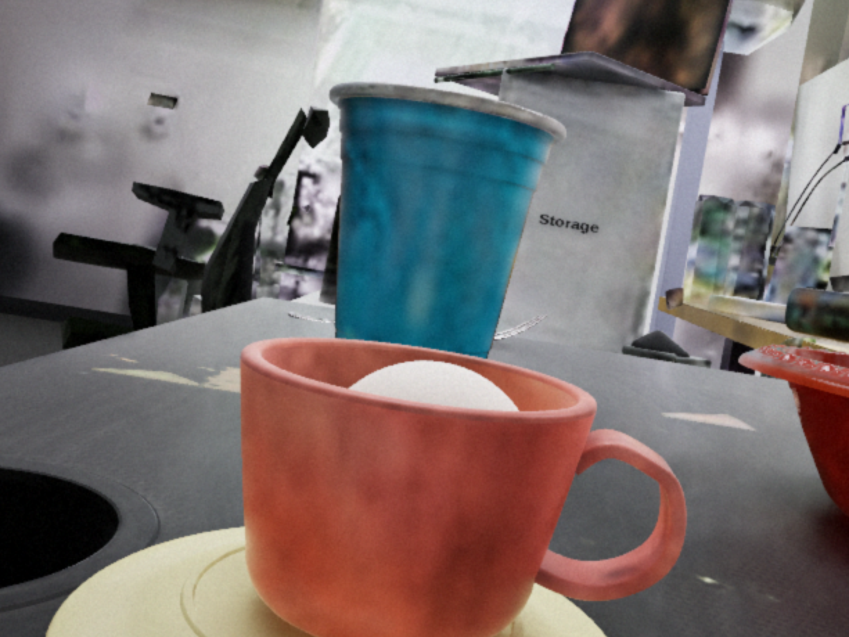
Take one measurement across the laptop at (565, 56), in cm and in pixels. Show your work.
Actual size ~ 45.4 cm
Opposite edges: (441, 83), (728, 21)
Size in pixels = sqrt((728 - 441)**2 + (83 - 21)**2) = 294 px
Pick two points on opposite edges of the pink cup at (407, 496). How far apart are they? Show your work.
Actual size ~ 6.9 cm
Opposite edges: (244, 496), (684, 496)
Size in pixels = 684 - 244 = 440 px
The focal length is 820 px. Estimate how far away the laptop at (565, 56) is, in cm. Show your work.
Distance from the camera = focal length * actual size / size in pixels = 820 * 45.4 / 294 = 126.6 cm
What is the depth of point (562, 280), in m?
1.203
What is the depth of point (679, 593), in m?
0.189
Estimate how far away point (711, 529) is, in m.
0.242
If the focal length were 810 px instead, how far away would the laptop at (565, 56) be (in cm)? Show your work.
Distance from the camera = focal length * actual size / size in pixels = 810 * 45.4 / 294 = 125.1 cm
